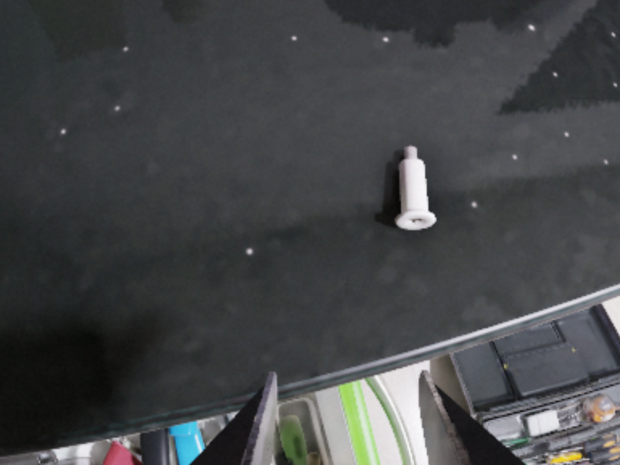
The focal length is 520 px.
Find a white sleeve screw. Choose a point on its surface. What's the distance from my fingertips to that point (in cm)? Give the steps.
Where the fingertips would meet: pixel (348, 384), depth ≈ 7.2 cm
White sleeve screw: pixel (413, 181), depth ≈ 14.1 cm
Forward = object depth - fingertip depth = 14.1 - 7.2 = 6.9 cm
Right of the fingertips ≈ 2.0 cm
Down from the fingertips ≈ -3.9 cm
Straight-line distance = √(forward² + right² + down²) = √(6.9² + 2.0² + (-3.9)²) = 8.2 cm
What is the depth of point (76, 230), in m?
0.13
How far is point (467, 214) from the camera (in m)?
0.15
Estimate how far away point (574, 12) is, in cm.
17.7
